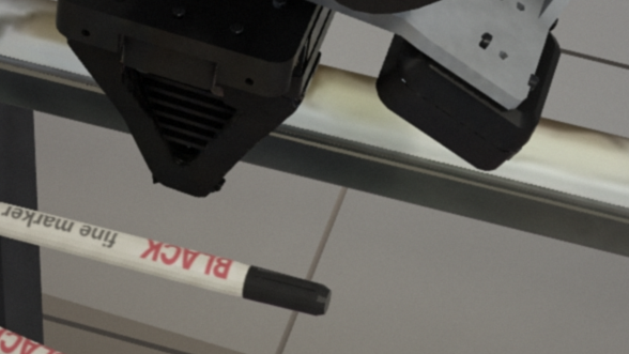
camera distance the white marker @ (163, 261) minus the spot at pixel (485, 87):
11.8 cm
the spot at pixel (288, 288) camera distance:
89.2 cm
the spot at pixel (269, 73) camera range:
77.1 cm
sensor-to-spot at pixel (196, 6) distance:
77.9 cm
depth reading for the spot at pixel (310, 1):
78.1 cm
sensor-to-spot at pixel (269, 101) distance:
80.2 cm
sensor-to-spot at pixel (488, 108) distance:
78.8 cm
